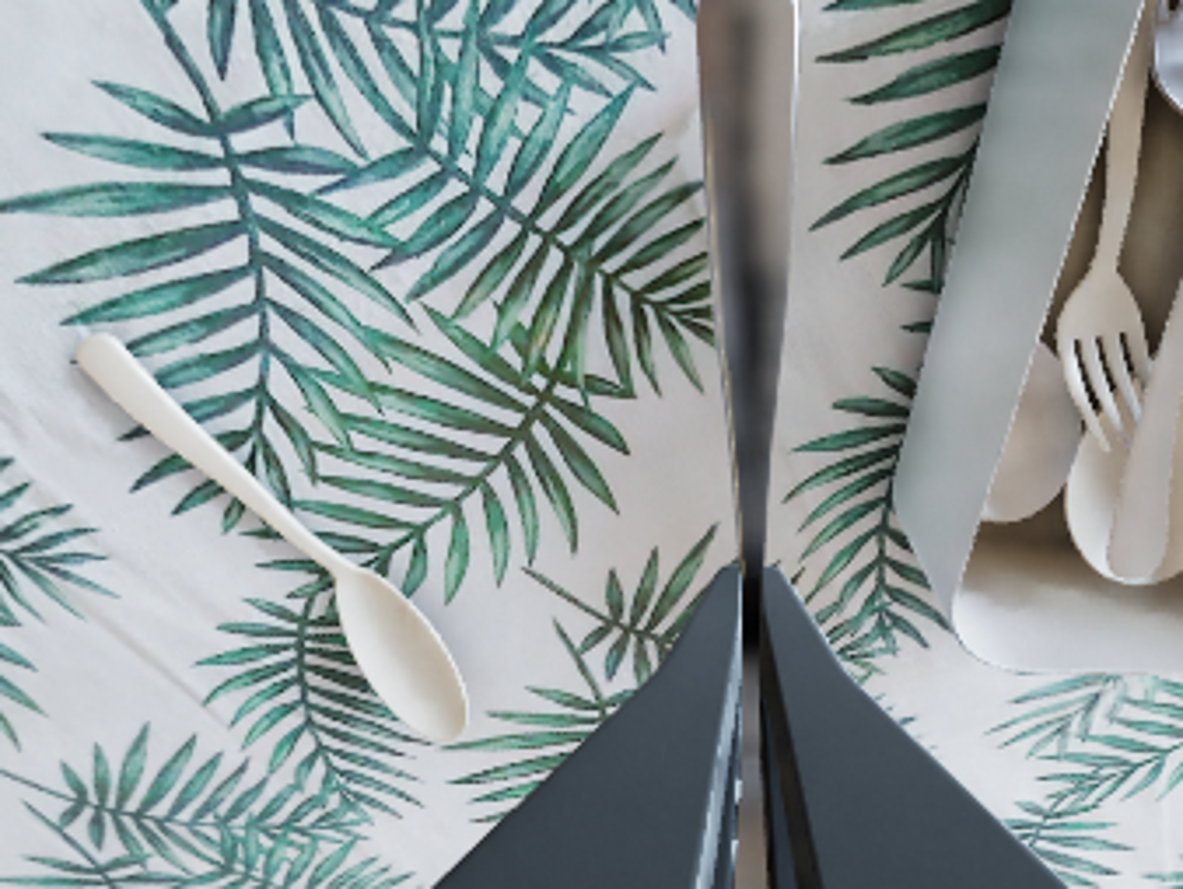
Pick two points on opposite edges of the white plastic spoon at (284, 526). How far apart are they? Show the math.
True size ≈ 15.5 cm
Endpoints: (114, 336), (464, 727)
Size in pixels = √((464 - 114)² + (727 - 336)²) = 525 px
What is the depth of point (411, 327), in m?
0.214
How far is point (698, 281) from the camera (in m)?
0.214
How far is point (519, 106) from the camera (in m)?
0.190
